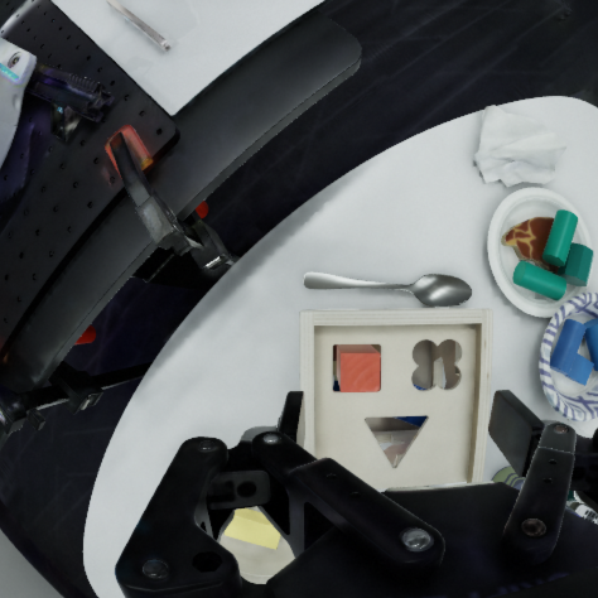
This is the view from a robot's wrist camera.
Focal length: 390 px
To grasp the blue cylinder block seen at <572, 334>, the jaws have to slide right.
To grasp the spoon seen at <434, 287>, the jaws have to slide right.
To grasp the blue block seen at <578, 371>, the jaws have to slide right.
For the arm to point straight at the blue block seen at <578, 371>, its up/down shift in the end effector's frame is 8 cm down.
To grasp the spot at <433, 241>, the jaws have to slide right.
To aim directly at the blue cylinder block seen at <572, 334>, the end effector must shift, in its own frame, down.
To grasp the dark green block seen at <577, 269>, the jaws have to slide right.
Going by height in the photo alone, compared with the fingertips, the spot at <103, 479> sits lower.
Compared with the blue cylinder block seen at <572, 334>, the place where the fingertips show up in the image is lower.
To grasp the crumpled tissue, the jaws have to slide right.
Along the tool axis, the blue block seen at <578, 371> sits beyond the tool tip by 21 cm.
